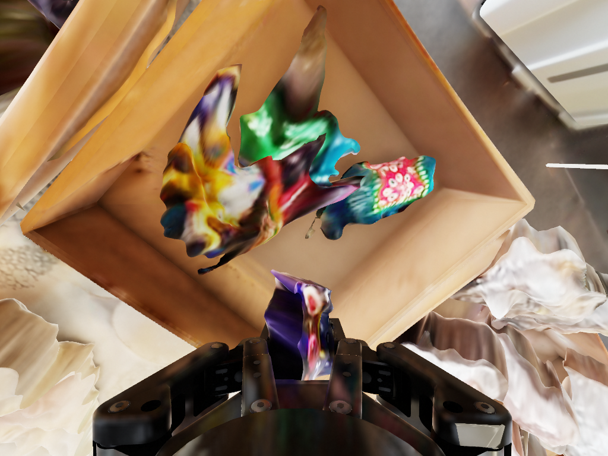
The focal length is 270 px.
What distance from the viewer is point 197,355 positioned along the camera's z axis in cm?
12.4

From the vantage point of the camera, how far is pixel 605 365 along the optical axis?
251 mm

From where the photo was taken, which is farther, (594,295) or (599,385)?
(599,385)

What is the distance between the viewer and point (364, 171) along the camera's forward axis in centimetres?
20.3

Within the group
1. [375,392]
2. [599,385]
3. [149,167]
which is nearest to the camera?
[375,392]

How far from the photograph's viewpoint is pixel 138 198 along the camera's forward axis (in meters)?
0.22

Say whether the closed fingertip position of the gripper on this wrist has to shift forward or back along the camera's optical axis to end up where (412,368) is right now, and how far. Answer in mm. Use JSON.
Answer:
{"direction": "back", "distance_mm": 71}

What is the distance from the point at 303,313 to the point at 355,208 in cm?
10.1

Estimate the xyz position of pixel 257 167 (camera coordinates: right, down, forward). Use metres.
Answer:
(-0.034, -0.044, 0.196)

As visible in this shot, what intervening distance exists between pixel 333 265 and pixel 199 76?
185 mm

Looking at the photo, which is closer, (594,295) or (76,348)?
(594,295)

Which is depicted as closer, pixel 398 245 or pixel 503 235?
pixel 503 235

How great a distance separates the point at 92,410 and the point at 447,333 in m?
0.33

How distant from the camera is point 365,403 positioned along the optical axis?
0.313 ft

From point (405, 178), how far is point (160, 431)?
20.6 centimetres

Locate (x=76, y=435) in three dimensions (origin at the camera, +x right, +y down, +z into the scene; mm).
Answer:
(-208, 190, 249)

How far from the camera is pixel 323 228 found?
0.789ft

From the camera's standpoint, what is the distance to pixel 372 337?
8.10 inches

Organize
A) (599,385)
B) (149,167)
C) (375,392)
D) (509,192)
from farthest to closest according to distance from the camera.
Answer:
(599,385) → (149,167) → (509,192) → (375,392)

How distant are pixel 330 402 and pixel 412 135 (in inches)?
8.09

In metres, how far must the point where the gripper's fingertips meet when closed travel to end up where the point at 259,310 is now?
0.08

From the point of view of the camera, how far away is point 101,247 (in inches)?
7.23

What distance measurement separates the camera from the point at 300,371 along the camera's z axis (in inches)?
5.39

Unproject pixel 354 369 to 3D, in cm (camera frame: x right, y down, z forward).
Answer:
(2.0, 5.5, 10.6)

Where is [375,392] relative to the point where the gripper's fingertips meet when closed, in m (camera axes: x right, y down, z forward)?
(0.035, 0.007, -0.056)

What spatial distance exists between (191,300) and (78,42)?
17.9 centimetres

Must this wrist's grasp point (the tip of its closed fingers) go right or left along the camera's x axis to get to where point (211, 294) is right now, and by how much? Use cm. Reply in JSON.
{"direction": "left", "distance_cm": 8.3}
